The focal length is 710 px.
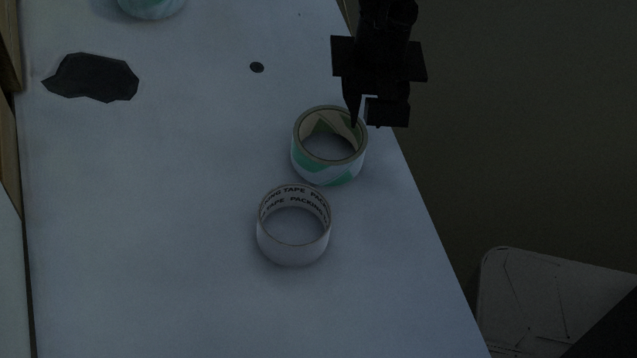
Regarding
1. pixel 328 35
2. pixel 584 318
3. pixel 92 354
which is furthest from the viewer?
pixel 584 318

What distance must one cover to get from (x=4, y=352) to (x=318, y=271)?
1.077 ft

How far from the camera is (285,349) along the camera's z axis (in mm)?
754

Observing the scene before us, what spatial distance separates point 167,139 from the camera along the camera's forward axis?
887mm

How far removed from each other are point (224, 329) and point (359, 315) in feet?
0.476

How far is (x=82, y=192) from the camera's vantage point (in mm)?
835

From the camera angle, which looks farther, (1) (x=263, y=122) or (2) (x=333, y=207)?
(1) (x=263, y=122)

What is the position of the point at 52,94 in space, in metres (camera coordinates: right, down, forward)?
(-0.334, -0.106, 0.909)

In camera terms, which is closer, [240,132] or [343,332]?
[343,332]

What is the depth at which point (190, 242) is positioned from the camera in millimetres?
813

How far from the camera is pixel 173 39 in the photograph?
978 millimetres

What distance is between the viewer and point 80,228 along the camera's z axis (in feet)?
2.659

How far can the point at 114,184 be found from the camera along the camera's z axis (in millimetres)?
845

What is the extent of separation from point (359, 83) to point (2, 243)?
0.385 meters

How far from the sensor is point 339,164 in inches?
32.79

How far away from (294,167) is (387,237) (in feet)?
0.476

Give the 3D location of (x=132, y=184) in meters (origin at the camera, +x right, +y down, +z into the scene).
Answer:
(-0.218, 0.006, 0.848)

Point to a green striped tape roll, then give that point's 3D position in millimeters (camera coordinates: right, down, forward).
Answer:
(322, 118), at (5, -75, 891)
